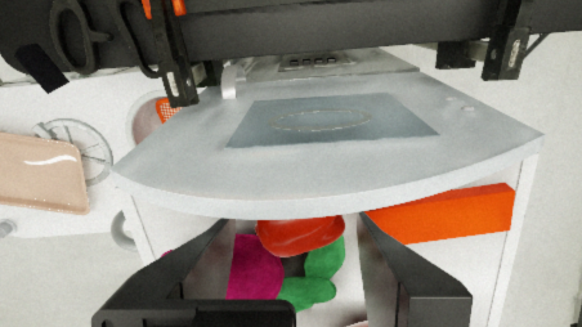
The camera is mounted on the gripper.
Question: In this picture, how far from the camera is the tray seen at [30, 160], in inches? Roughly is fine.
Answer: Along the camera's viewing axis, the tray seen at [30, 160] is 24 inches out.

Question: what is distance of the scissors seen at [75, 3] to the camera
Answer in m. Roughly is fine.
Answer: From where the picture was taken, the scissors seen at [75, 3] is about 0.27 meters away.

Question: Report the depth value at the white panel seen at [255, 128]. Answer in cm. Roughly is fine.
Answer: The z-distance from the camera to the white panel seen at [255, 128] is 23 centimeters.

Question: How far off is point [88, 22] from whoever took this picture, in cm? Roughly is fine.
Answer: From the viewpoint of this photo, point [88, 22] is 28 centimeters away.

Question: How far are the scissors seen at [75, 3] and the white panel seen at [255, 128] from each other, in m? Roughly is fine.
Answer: The white panel seen at [255, 128] lies at a distance from the scissors seen at [75, 3] of about 0.18 meters.

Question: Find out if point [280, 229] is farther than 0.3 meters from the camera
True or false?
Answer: false

